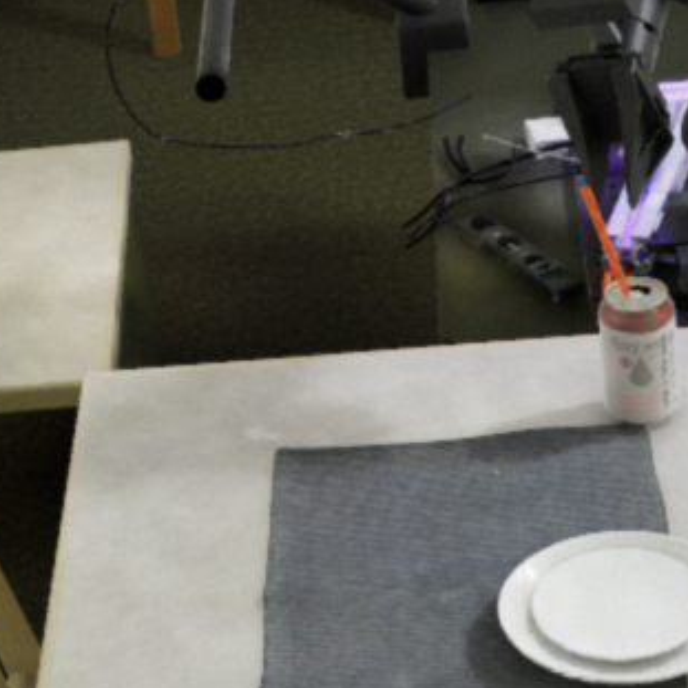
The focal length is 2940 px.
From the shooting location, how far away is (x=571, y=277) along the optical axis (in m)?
2.843

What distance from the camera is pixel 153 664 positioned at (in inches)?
93.68

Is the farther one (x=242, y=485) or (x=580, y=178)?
(x=580, y=178)

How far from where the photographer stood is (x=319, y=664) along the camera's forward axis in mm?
2356

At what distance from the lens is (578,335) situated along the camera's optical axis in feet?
9.132

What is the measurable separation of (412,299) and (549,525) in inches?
71.16

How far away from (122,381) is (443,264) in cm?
36.7

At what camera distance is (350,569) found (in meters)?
2.460

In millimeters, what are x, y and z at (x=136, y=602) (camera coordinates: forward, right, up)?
(2452, -173, -215)

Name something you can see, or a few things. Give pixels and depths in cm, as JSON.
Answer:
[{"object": "large white plate", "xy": [669, 662], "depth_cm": 230.9}, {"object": "small white plate", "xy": [582, 591], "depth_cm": 238.7}, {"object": "drink can", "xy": [636, 319], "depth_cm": 254.1}, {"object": "dark grey bar", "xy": [569, 284], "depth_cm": 283.3}]

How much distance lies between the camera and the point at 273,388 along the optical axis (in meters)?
2.713

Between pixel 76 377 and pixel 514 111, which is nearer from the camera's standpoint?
pixel 514 111

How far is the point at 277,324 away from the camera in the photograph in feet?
13.972

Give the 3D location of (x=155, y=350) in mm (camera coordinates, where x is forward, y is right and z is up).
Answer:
(4017, -257, -9)

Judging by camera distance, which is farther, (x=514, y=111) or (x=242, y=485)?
(x=514, y=111)

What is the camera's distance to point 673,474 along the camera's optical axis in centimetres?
253.8

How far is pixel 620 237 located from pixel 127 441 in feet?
1.716

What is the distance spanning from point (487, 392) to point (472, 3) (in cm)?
86.3
